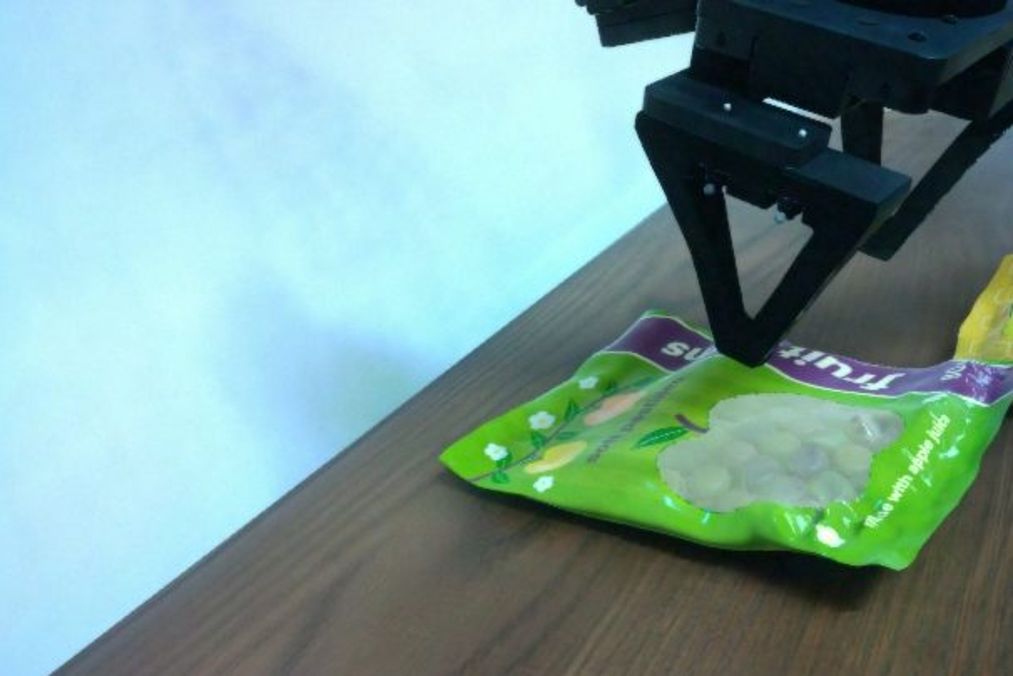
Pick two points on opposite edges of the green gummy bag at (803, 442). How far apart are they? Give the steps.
Real size ≈ 18.3 cm
Edge pixels: (515, 408), (979, 464)
Size in pixels = √((979 - 515)² + (464 - 408)²) = 467 px
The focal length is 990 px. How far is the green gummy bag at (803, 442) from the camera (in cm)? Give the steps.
Depth = focal length · real size / size in pixels = 990 · 18.3 / 467 = 38.8 cm
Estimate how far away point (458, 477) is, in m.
0.401
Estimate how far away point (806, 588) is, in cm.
30.2
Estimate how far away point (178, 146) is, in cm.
43.4
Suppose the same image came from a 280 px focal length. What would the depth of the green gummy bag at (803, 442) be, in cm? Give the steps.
Depth = focal length · real size / size in pixels = 280 · 18.3 / 467 = 11.0 cm
